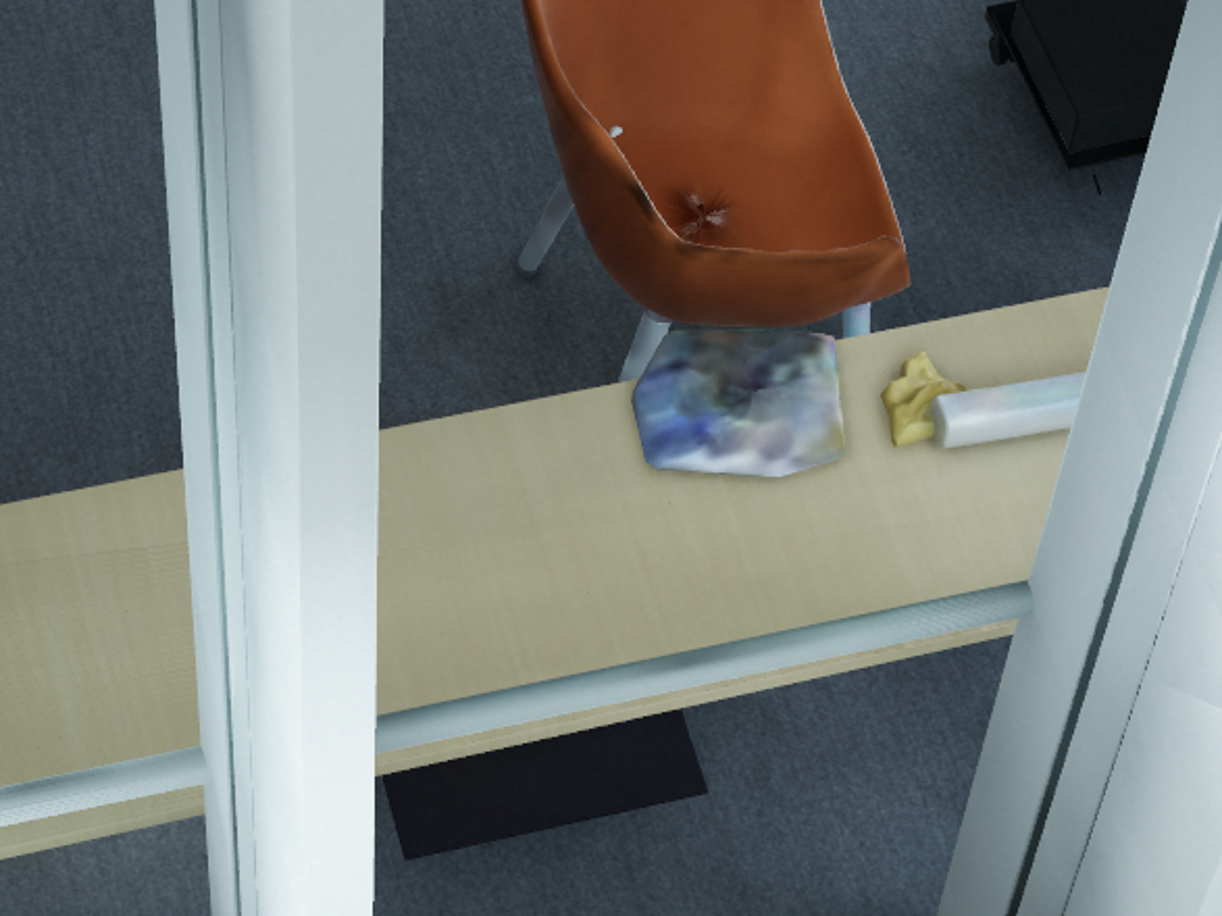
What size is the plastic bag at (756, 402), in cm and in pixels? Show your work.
Actual span ≈ 25.8 cm
Endpoints: (631, 402), (840, 402)
Span in pixels = 840 - 631 = 209 px
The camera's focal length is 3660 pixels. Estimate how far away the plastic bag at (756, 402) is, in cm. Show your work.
Distance from the camera = focal length * actual span / span in pixels = 3660 * 25.8 / 209 = 451.8 cm
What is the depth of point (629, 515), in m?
4.391
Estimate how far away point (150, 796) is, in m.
4.101
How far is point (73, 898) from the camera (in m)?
4.797
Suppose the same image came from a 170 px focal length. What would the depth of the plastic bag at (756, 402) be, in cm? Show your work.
Distance from the camera = focal length * actual span / span in pixels = 170 * 25.8 / 209 = 21.0 cm
